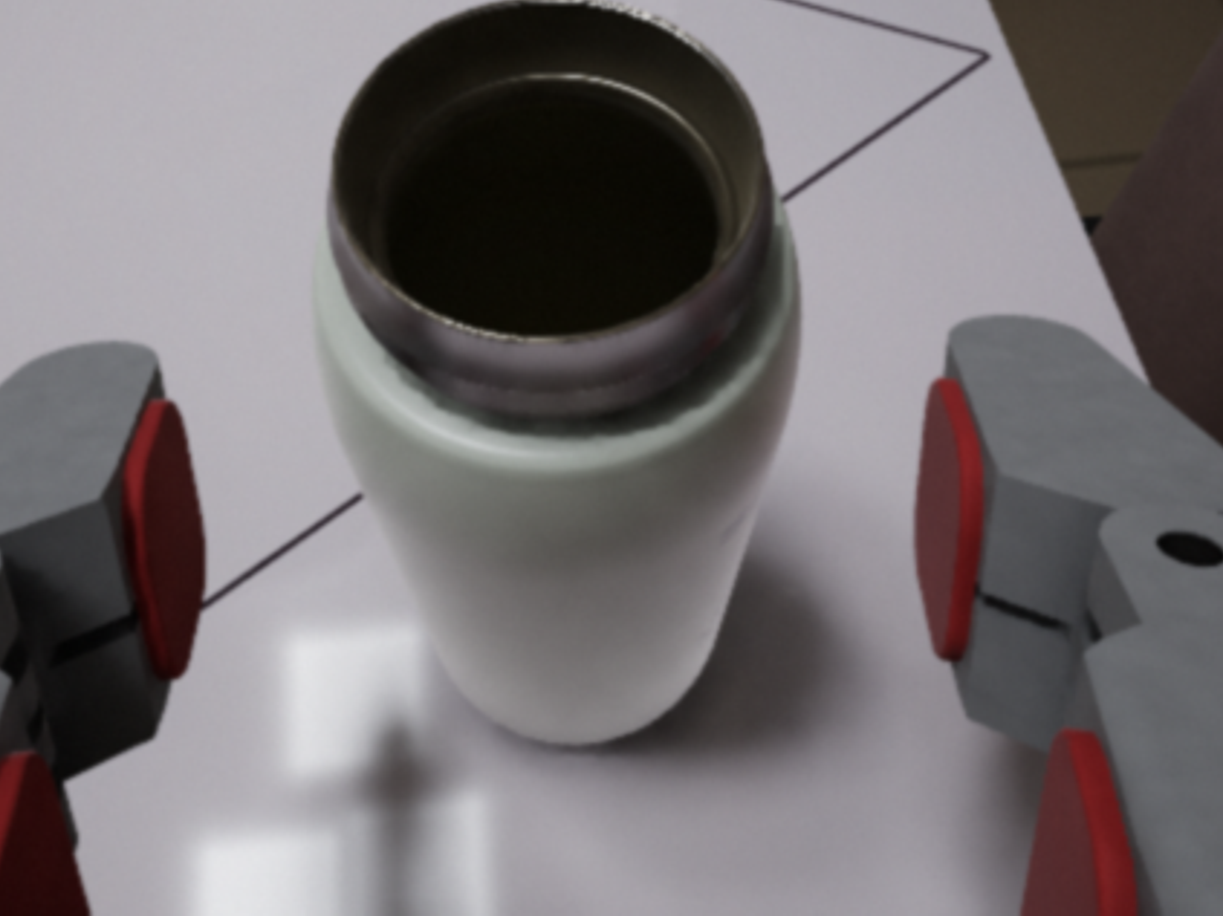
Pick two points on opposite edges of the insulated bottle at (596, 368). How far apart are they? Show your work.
Real span ≈ 5.7 cm
Opposite edges: (318, 368), (797, 368)
Span in pixels = 797 - 318 = 479 px
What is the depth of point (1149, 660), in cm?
9.7
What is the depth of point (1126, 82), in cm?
128.9
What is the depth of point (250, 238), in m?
0.320
